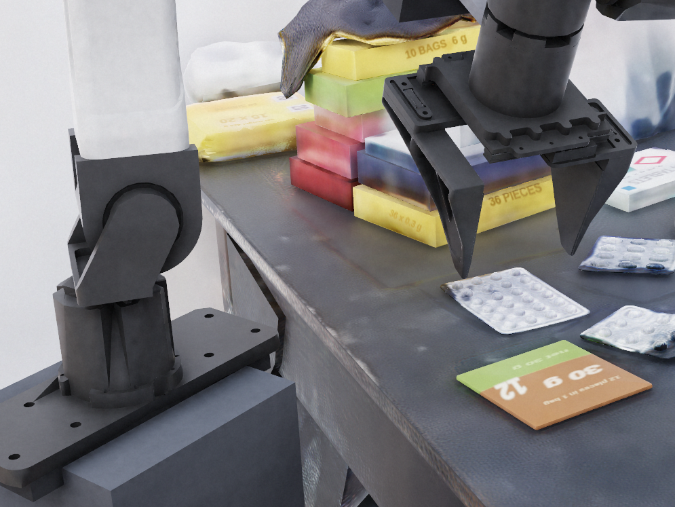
est. distance the surface at [296, 106] to the small blister pack at pixel [612, 259] - 39 centimeters
measured distance the white blister pack at pixel [505, 292] to the surface at [278, 325] - 31 centimeters
the dark blue medicine box at pixel [419, 197] camera distance - 91 centimeters
the bent blister pack at pixel [649, 341] depth - 74 centimeters
range the bent blister pack at pixel [649, 341] to the green brown medicine carton at pixel [578, 389] - 7 centimeters
